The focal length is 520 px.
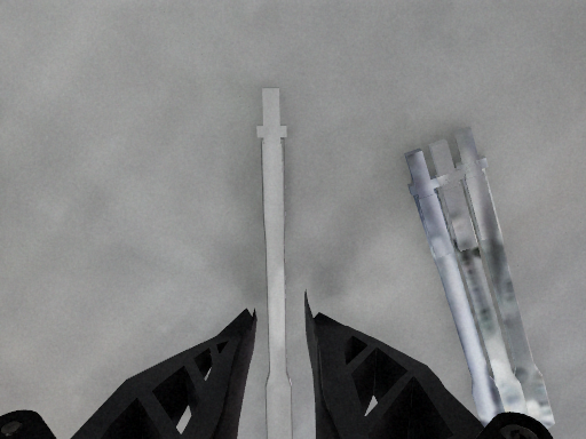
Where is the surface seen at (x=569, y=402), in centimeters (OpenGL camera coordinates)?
(8.1, -5.4, -15.1)

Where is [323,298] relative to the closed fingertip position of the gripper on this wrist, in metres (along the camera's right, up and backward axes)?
(0.011, 0.001, -0.007)

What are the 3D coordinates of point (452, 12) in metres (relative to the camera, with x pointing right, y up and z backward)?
(0.035, 0.045, -0.113)

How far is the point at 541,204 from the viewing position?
129mm

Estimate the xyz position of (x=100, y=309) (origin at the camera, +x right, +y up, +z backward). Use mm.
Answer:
(-52, -24, -140)

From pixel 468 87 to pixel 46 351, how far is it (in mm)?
131

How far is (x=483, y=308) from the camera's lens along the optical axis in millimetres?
138

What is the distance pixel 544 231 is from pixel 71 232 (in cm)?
12.0

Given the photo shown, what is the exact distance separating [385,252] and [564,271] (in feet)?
0.16

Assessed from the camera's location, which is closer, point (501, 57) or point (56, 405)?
point (501, 57)

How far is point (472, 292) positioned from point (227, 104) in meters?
0.08

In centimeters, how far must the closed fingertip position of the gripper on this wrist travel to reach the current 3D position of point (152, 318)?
3.6

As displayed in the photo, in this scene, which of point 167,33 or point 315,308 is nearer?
point 167,33

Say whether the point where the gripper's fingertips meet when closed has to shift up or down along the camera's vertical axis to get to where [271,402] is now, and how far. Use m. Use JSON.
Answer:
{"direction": "down", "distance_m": 0.030}

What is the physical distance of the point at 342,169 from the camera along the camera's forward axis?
12.6 centimetres

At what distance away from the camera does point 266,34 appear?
11.5 centimetres

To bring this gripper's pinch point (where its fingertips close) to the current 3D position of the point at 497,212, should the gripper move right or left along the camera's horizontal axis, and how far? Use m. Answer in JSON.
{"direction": "right", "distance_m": 0.054}

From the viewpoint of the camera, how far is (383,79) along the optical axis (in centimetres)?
11.8

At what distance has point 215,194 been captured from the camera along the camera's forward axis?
12.8 cm

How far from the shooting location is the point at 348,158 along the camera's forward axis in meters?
0.12

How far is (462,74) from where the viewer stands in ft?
0.39

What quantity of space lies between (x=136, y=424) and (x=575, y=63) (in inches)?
4.71

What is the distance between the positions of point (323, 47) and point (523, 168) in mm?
57

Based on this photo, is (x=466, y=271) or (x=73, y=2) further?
(x=466, y=271)

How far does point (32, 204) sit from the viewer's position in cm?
12.9
